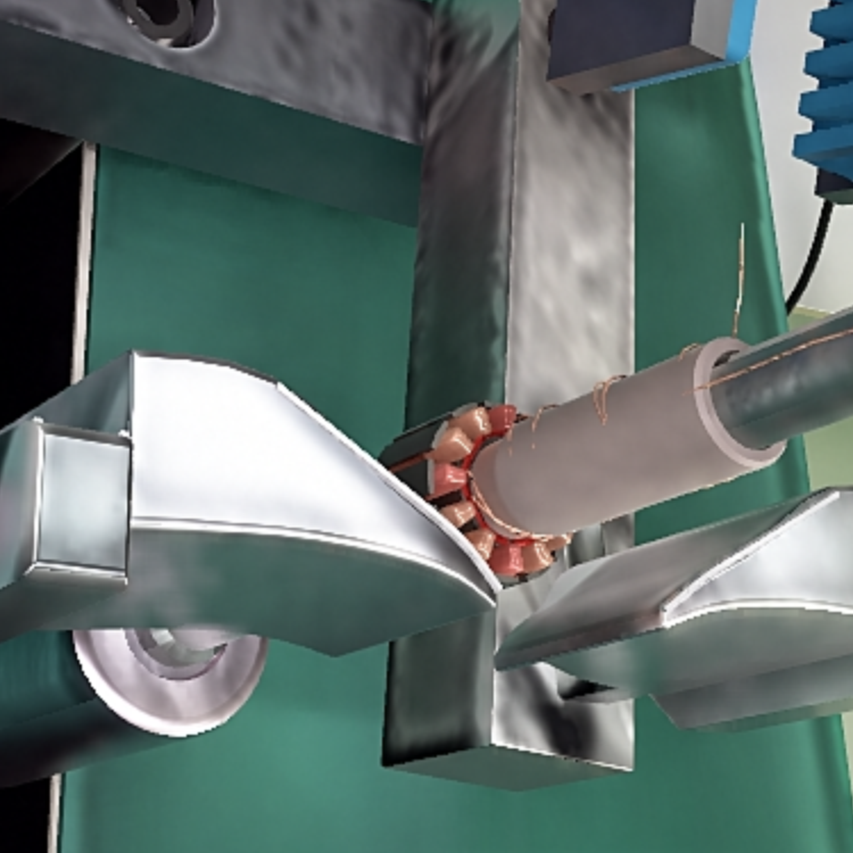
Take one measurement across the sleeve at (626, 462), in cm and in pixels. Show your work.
Actual size ≈ 1.1 cm
Opposite edges: (598, 389), (644, 506)
Size in the image = √((644 − 598)² + (506 − 389)²) = 126 px
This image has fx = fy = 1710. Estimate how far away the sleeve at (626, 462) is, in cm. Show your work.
Distance from the camera = focal length × actual size ÷ size in the image = 1710 × 1.1 ÷ 126 = 14.9 cm
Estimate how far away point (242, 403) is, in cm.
13.2
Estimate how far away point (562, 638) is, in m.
0.164
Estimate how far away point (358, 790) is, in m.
0.276
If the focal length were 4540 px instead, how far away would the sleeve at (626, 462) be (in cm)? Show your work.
Distance from the camera = focal length × actual size ÷ size in the image = 4540 × 1.1 ÷ 126 = 39.6 cm
